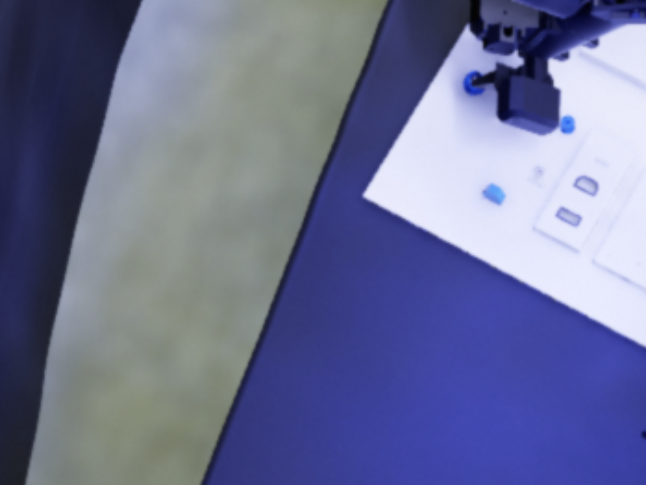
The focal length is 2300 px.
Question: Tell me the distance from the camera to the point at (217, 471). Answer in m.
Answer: 2.16

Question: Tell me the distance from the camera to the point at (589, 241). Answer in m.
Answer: 2.20

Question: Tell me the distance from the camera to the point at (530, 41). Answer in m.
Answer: 2.11

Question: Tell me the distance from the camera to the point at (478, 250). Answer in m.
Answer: 2.20

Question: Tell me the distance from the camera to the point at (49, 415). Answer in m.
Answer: 2.96

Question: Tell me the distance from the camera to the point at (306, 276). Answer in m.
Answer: 2.21

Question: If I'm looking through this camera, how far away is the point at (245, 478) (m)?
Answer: 2.15

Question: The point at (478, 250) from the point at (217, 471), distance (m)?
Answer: 0.33

